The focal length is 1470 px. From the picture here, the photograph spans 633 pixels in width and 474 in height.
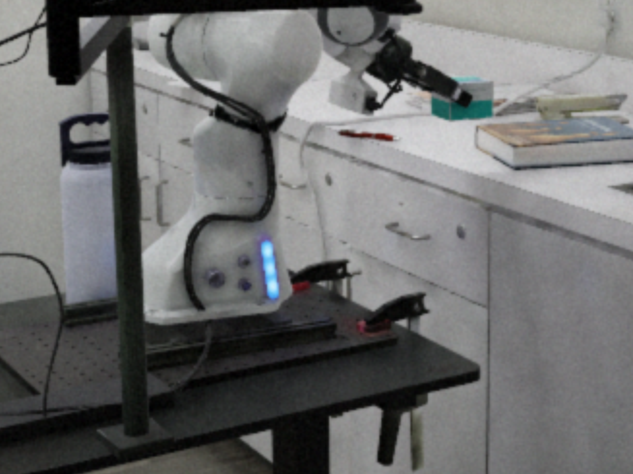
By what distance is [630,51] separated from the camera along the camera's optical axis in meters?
2.863

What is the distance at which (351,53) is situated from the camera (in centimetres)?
216.2

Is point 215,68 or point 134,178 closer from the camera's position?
point 134,178

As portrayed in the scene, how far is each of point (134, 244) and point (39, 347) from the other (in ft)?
1.308

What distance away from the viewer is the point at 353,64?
2183 mm

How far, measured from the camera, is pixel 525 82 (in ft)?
10.303

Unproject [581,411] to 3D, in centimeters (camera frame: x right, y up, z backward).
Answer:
(39.0, -25.7, -216.6)

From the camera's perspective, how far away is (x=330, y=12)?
201.9 centimetres

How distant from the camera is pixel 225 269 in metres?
1.868

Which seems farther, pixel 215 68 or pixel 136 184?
pixel 215 68

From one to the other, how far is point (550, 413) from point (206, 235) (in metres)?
0.673

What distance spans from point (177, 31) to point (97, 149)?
23.6 centimetres

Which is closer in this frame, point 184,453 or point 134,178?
point 134,178

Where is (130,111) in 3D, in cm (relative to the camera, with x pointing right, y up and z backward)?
(-19.0, 12.9, -151.7)

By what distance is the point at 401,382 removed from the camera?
177.2cm

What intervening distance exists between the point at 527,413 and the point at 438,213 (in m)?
0.366

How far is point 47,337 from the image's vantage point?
1.931 meters

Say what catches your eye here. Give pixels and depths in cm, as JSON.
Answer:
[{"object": "cabinet door", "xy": [597, 366], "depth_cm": 211.8}, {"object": "drawer", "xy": [421, 246], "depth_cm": 249.8}]
